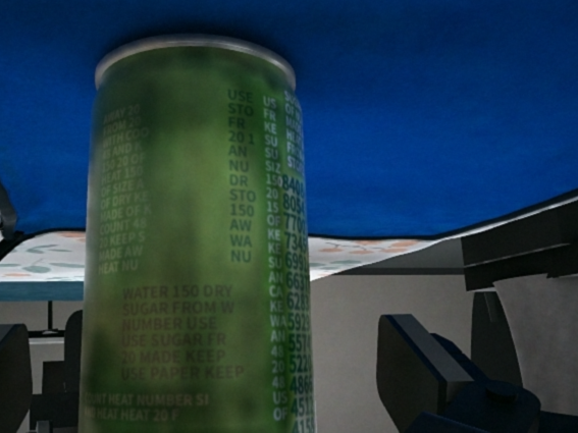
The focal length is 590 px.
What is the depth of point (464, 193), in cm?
29.7
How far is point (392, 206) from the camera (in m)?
0.327
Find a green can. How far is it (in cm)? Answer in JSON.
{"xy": [180, 312], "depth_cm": 12.1}
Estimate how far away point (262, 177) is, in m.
0.133
